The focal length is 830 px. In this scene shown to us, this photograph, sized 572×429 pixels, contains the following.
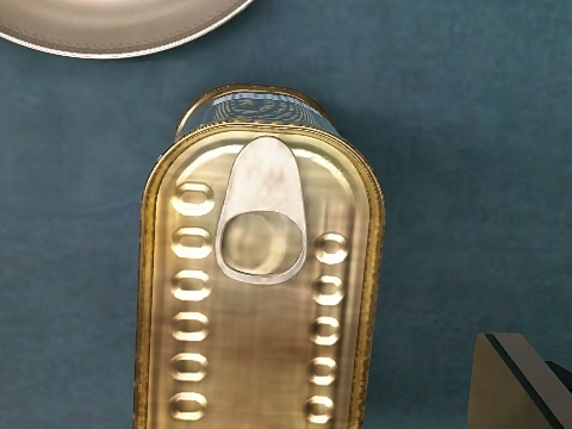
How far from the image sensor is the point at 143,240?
180 millimetres

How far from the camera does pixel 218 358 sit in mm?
192

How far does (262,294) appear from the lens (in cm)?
18.9

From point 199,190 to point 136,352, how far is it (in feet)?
0.130

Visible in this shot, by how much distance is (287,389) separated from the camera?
0.195m

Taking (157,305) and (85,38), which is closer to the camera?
(157,305)

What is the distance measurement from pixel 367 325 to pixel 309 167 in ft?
0.126

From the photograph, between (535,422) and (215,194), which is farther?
(215,194)

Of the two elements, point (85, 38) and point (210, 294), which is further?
point (85, 38)

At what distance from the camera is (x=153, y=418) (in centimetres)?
19.5

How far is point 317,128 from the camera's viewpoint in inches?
6.95

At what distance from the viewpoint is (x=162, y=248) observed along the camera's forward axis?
0.185m

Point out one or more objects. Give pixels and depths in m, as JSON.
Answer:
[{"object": "can", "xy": [261, 167], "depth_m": 0.179}]

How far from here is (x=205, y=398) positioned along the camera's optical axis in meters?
0.194

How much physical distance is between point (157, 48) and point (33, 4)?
4.1 cm

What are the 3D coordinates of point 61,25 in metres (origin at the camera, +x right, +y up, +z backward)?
(-0.068, 0.057, -0.250)

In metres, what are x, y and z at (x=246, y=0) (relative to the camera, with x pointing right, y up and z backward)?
(-0.012, 0.063, -0.244)
